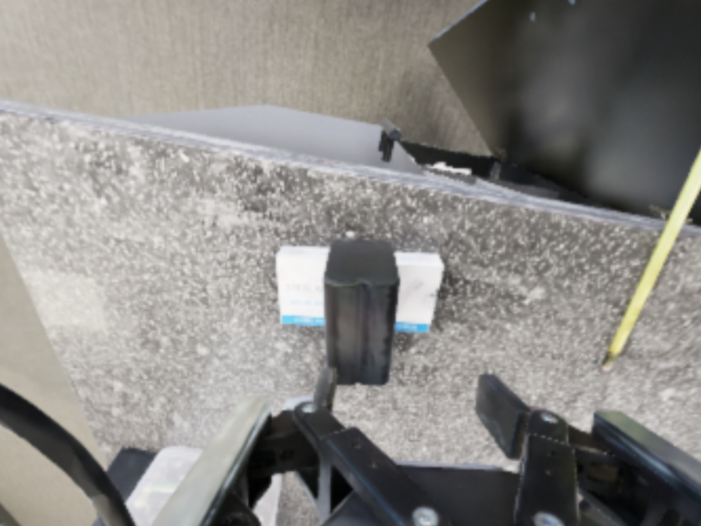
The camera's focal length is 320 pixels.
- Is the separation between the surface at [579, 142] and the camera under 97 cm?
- yep
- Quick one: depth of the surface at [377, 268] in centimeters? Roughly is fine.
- Maybe 17 cm.
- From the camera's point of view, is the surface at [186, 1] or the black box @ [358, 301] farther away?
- Probably the surface at [186, 1].
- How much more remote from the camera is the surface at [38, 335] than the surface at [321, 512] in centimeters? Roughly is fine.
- 128 cm.
